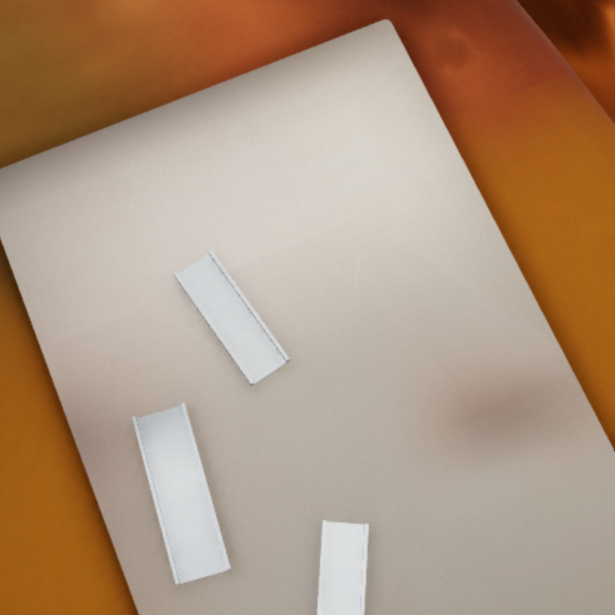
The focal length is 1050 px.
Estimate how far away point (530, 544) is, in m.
0.36
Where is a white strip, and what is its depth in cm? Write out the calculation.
Position in the image: (181, 538)
Edges: (158, 412), (203, 577)
Apparent span = sqrt((203 - 158)**2 + (577 - 412)**2) = 171 px
Actual span ~ 6.1 cm
Distance = focal length * actual span / apparent span = 1050 * 6.1 / 171 = 37.5 cm
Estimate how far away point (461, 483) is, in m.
0.37
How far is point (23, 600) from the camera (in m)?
0.38
